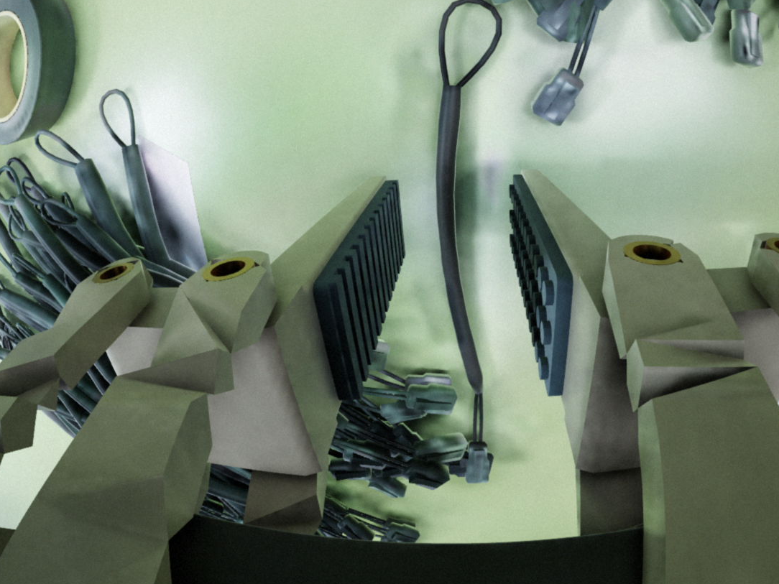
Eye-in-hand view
> Is the gripper pointing at the cord at <444, 133> tightly enough, meaning within 0.7 centimeters? (yes/no)
No
> In your own frame, how far and which ways do you need to move to touch point <515, 102>?
1.6 centimeters to the right; 2.5 centimeters up; 2.5 centimeters forward
> How far sideways must you move the gripper to be aligned with point <228, 40>?
6.7 centimeters to the left
> Lateral offset, tool tip to point <694, 233>?
7.7 centimeters to the right
> Based on the hand-eye camera, up or down to aim at point <694, 233>?
Down
